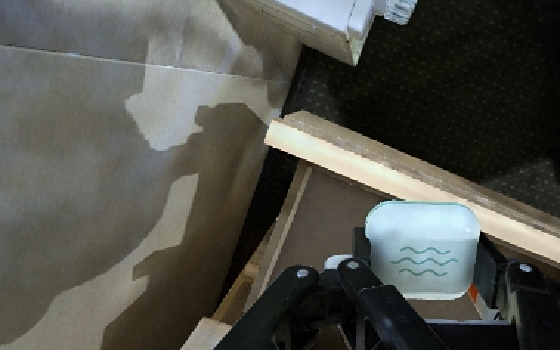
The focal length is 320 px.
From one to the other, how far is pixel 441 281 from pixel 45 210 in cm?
24.3

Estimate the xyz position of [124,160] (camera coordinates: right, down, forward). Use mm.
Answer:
(-116, -10, 299)

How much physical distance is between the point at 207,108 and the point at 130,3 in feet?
0.549

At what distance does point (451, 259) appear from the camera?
128mm

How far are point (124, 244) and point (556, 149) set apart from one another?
39.06 inches

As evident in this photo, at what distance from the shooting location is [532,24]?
688 millimetres

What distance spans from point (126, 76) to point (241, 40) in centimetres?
20.0

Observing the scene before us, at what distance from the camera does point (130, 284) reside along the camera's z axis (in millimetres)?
400

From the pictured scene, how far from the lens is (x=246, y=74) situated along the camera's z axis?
0.485 meters

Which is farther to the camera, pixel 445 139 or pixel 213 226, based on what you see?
pixel 445 139

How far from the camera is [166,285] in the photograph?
0.511 meters

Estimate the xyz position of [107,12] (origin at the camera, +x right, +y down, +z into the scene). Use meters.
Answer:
(-0.096, -0.096, 0.229)

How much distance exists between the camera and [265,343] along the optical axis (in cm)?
8.3

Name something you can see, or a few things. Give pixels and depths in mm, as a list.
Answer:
- small white case [441,250]: 129 mm

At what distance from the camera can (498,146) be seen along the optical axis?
2.540ft

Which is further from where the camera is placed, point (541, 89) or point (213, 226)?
point (541, 89)

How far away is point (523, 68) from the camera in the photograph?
714 millimetres

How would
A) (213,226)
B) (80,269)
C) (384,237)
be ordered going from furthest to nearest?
(213,226) > (80,269) > (384,237)
